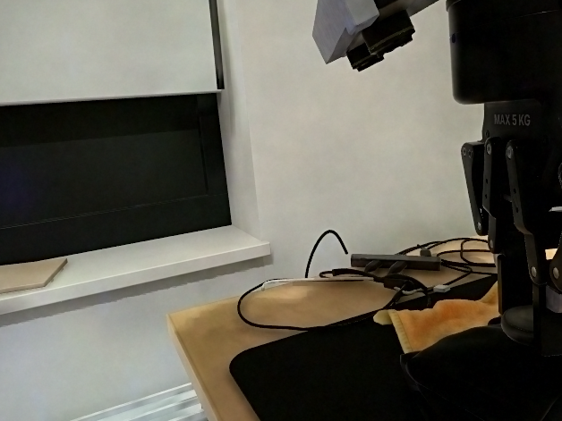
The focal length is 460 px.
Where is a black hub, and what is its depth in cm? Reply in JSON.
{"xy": [370, 265], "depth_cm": 57.4}
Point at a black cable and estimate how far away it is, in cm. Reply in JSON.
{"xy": [463, 264], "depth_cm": 56.6}
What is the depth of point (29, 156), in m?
0.694
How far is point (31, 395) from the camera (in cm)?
58.8
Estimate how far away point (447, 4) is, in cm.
21.9
